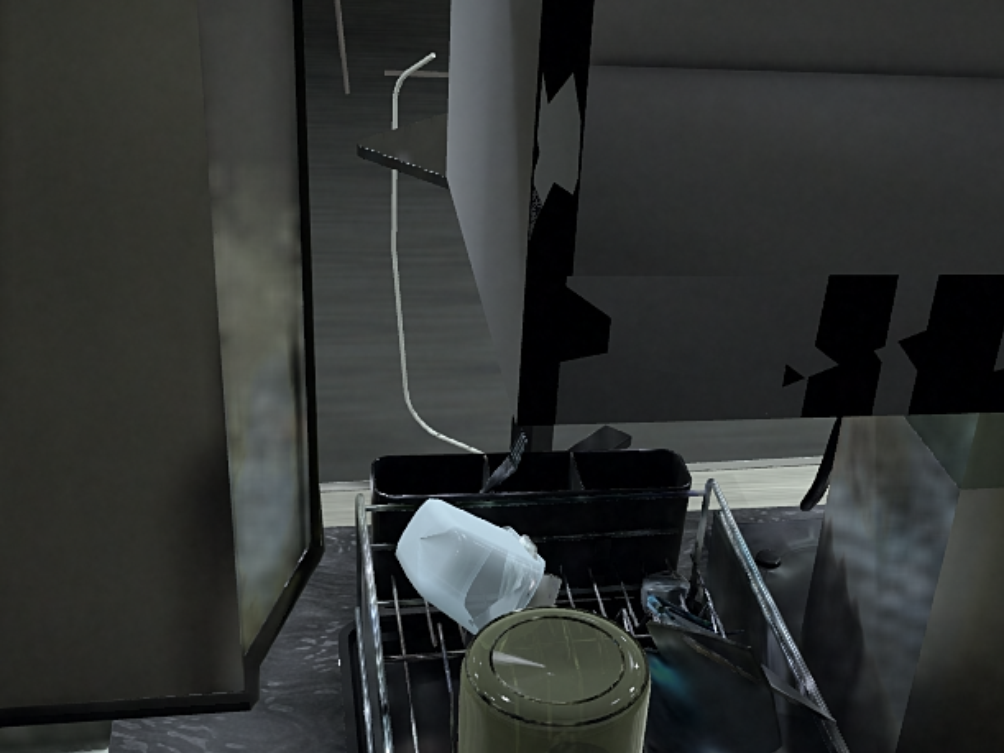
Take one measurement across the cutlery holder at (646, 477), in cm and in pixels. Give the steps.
Actual size ≈ 26.1 cm
Edge pixels: (371, 480), (686, 467)
Size in the image = √((686 - 371)² + (480 - 467)²) = 315 px
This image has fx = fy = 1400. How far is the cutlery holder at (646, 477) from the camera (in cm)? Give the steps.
Depth = focal length · actual size / size in the image = 1400 · 26.1 / 315 = 116.0 cm
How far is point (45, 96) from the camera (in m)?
0.479
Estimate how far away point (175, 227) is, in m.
0.512
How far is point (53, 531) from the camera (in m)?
0.566
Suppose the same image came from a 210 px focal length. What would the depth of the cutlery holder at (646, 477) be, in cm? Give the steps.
Depth = focal length · actual size / size in the image = 210 · 26.1 / 315 = 17.4 cm
